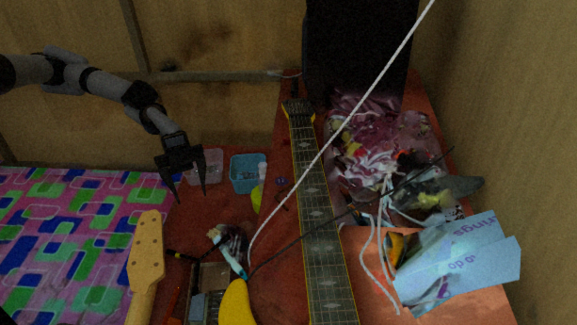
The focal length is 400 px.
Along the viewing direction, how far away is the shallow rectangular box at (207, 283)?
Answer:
Approximately 87.1 cm.
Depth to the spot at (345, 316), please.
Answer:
Approximately 47.3 cm.
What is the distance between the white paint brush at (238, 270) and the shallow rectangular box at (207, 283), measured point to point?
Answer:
I get 7.3 cm.
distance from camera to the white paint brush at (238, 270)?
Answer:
88.5 cm or so.
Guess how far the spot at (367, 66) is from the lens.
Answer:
It's about 81.0 cm away.
